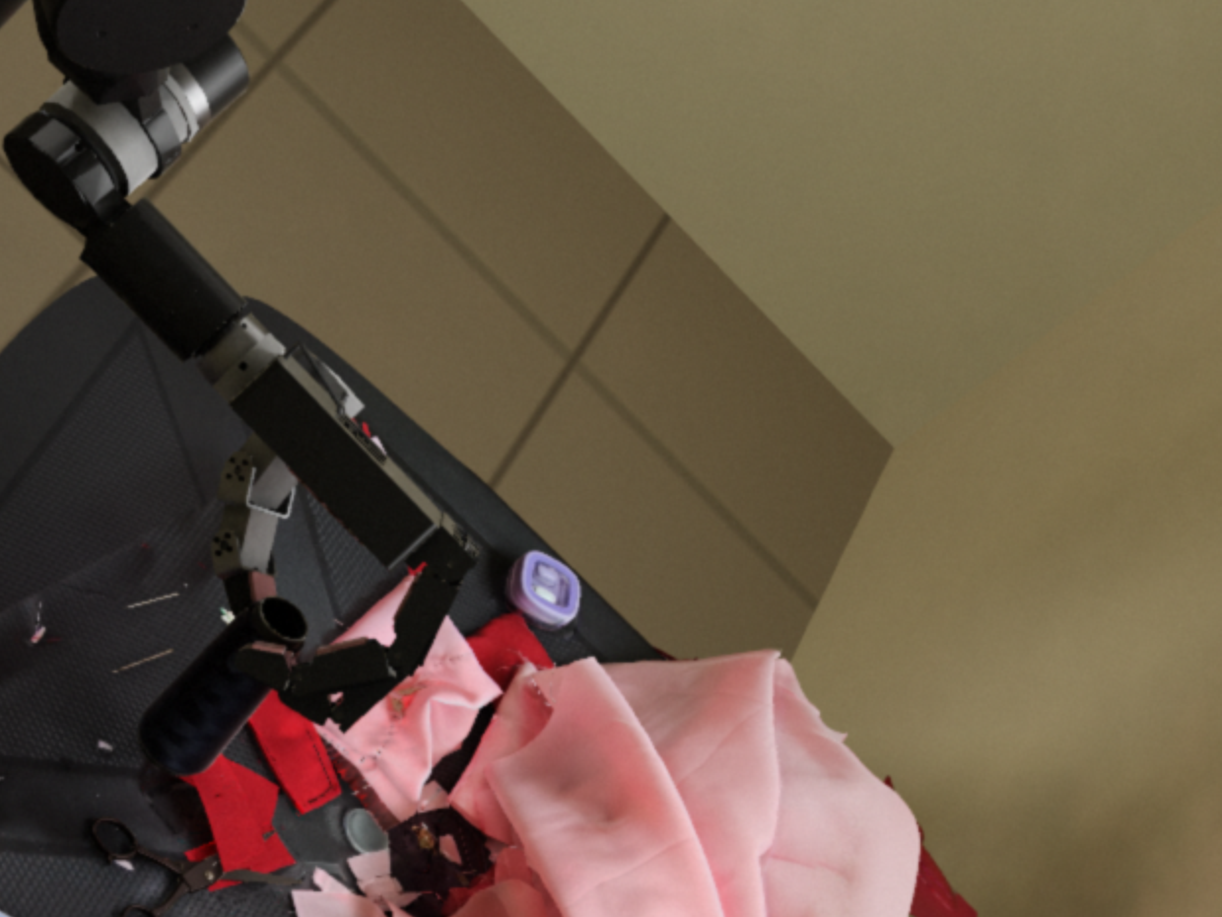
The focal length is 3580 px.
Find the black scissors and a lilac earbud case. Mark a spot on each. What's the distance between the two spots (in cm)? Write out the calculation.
Black scissors: at (205, 878), depth ≈ 218.1 cm
Lilac earbud case: at (537, 588), depth ≈ 252.6 cm
Difference across the image ≈ 25.3 cm
Depth difference = 252.6 − 218.1 = 34.5 cm
Distance = √(difference across the image² + depth difference²) = √(25.3² + 34.5²) = 42.8 cm
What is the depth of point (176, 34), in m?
1.77
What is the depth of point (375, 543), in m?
2.03
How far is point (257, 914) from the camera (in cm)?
221.1
